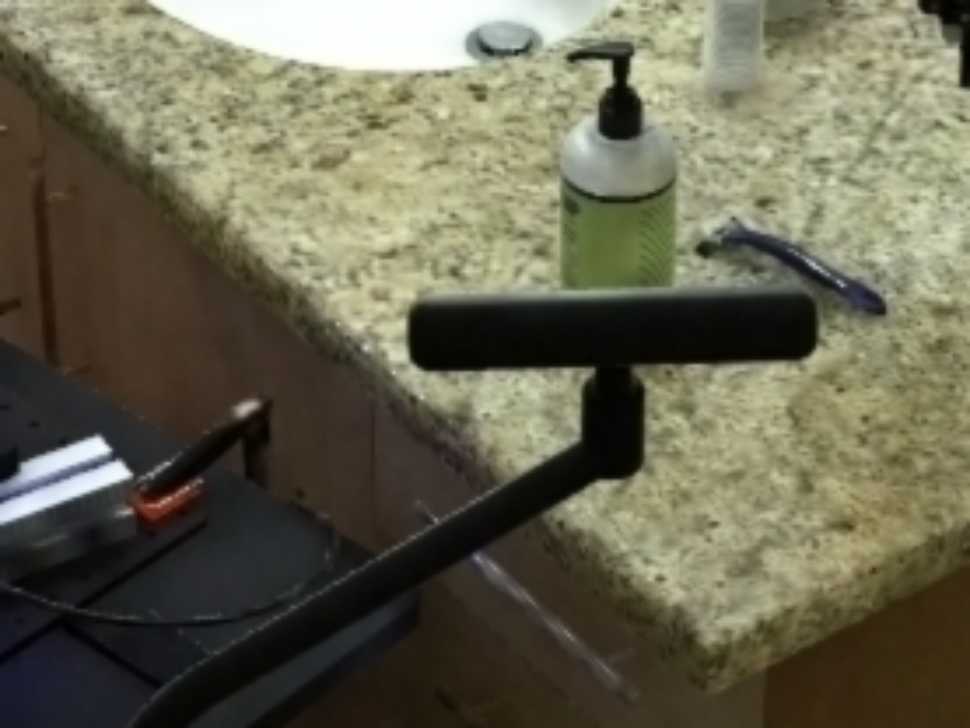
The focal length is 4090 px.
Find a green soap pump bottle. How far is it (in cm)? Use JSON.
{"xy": [604, 176], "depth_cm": 231.2}
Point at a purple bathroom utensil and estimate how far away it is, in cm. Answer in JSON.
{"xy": [786, 250], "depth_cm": 242.6}
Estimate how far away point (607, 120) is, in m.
2.313
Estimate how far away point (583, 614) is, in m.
2.332
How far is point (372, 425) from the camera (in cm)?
246.0
